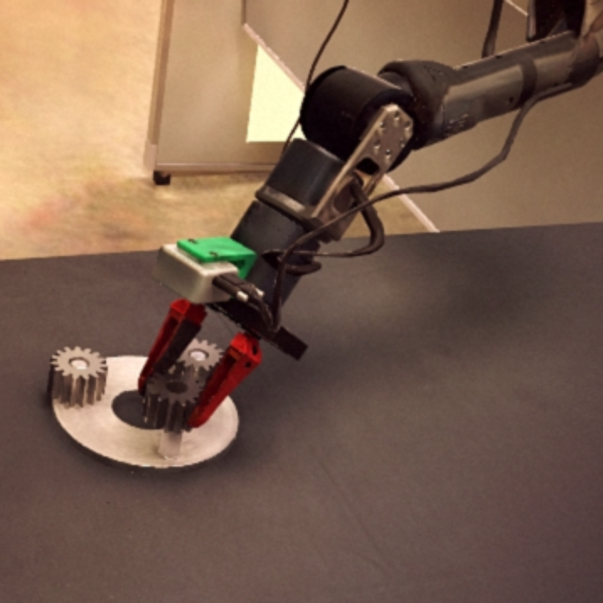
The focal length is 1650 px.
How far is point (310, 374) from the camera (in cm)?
129.1
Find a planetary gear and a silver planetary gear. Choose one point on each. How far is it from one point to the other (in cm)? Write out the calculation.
Planetary gear: pixel (83, 393), depth ≈ 119.0 cm
Silver planetary gear: pixel (177, 388), depth ≈ 114.7 cm
Difference in the image plane ≈ 6.8 cm
Depth difference = 119.0 - 114.7 = 4.3 cm
Total distance = √(difference in the image plane² + depth difference²) = √(6.8² + 4.3²) = 8.0 cm
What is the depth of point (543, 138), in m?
2.302
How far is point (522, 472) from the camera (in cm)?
121.6
